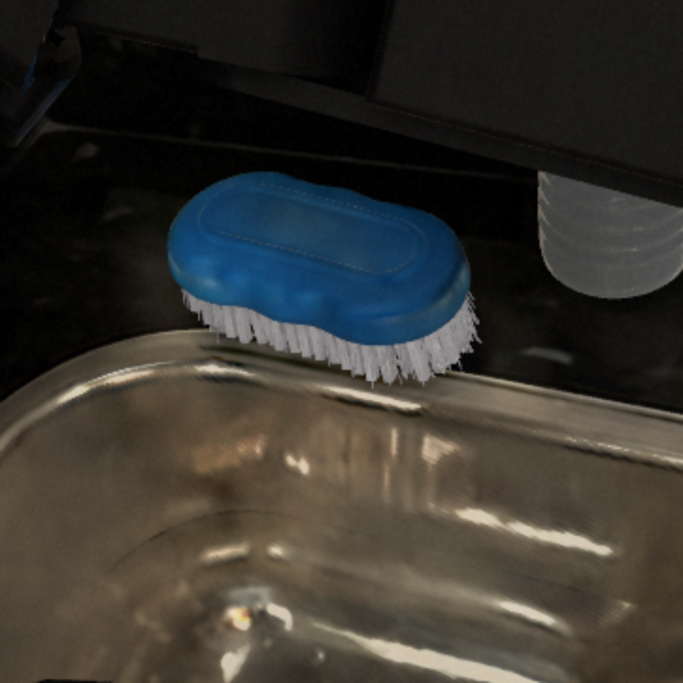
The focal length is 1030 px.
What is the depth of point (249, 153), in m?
0.517
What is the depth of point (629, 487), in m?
0.388
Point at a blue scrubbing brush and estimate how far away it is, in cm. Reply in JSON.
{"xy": [299, 282], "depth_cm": 39.1}
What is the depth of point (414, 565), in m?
0.497
